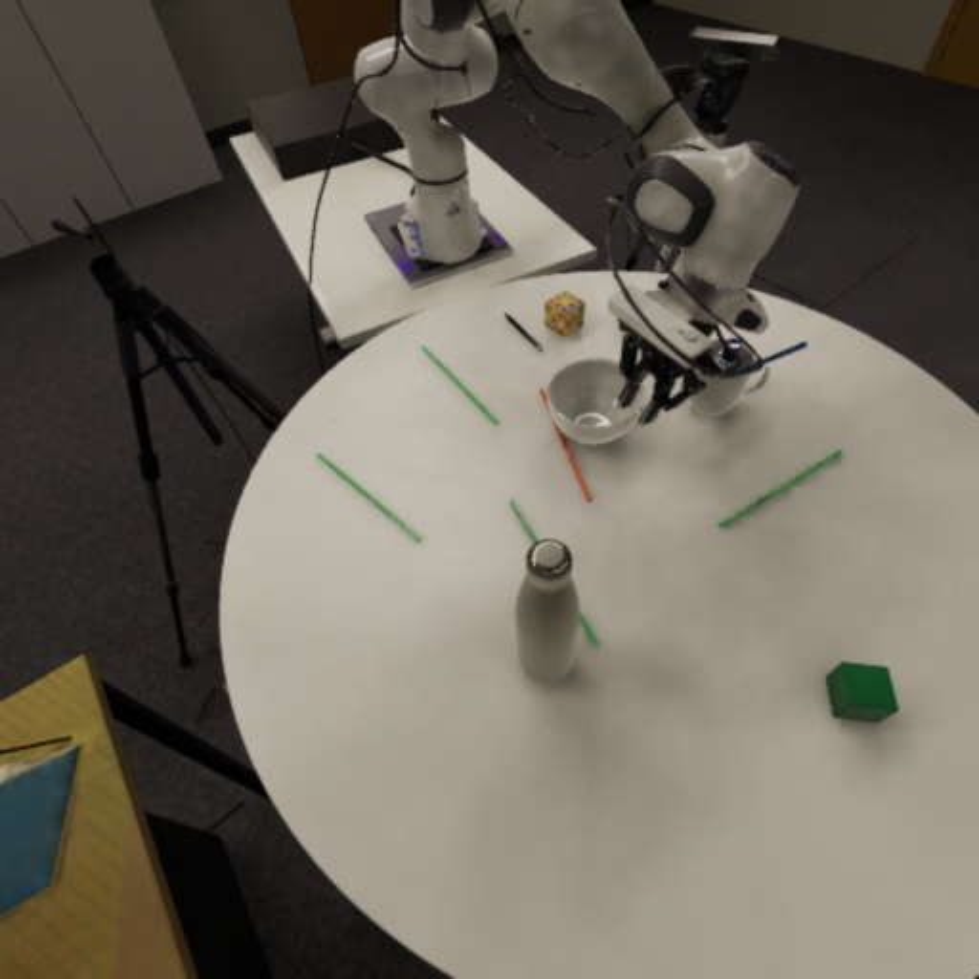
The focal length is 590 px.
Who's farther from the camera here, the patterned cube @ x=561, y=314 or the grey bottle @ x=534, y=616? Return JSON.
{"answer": "patterned cube"}
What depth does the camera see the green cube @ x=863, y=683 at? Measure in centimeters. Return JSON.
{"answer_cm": 64.8}
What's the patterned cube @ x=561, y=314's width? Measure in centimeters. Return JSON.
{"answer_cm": 7.3}
